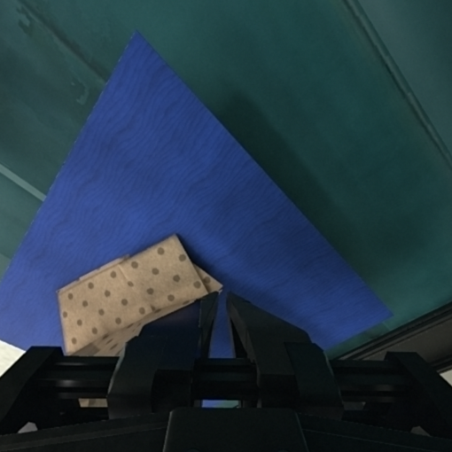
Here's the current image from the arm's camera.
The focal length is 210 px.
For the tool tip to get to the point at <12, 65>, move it 237 mm to the left, 197 mm up and 165 mm forward.
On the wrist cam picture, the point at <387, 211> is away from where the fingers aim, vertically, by 26 mm up.
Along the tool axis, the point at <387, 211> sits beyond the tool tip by 177 mm.
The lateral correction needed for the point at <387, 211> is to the right.
